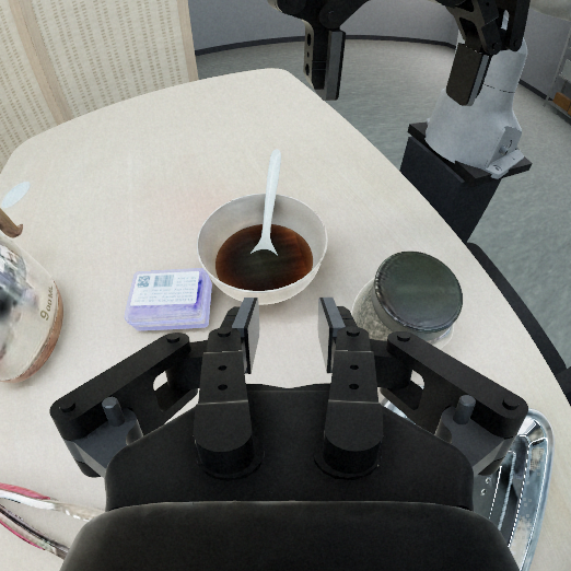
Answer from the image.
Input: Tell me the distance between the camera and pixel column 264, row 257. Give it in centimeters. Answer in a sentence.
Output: It's roughly 30.3 centimeters from the lens.
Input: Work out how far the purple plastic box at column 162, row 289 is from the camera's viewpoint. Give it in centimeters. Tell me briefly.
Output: Close to 27.4 centimeters.
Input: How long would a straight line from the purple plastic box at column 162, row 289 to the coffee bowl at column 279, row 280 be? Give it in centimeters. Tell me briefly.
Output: Just about 11.1 centimeters.
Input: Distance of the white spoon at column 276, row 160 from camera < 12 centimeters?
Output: no
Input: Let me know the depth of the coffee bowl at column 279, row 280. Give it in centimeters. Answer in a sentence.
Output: The depth is 28.8 centimeters.
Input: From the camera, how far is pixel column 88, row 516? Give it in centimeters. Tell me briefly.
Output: Maybe 15.7 centimeters.
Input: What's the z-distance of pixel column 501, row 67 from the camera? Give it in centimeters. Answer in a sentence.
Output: Pixel column 501, row 67 sits about 27.0 centimeters away.
